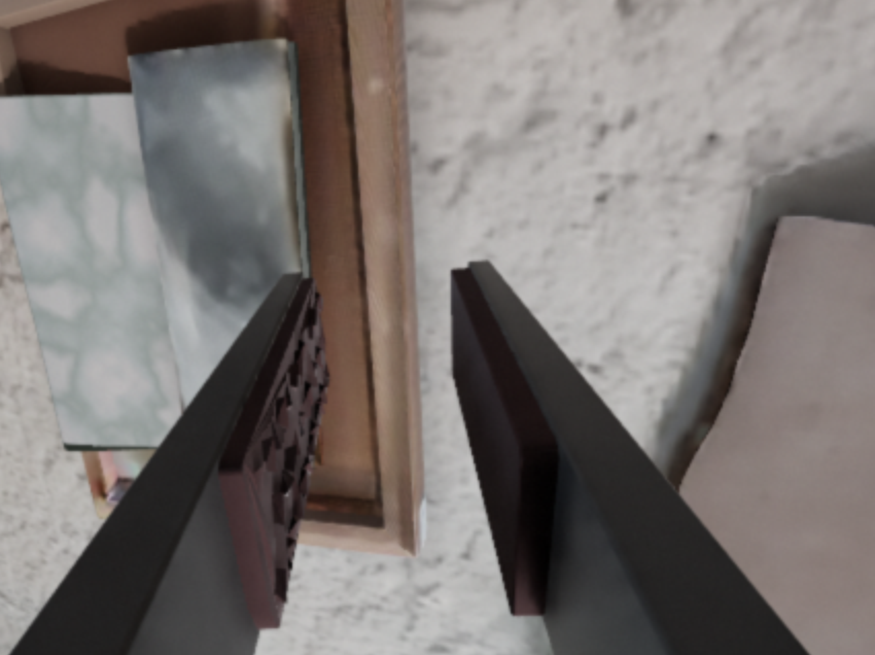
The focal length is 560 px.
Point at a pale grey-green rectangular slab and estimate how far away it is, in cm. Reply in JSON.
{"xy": [73, 198], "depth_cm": 17.7}
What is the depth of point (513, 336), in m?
0.063
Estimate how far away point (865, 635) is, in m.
0.143
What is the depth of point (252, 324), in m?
0.072
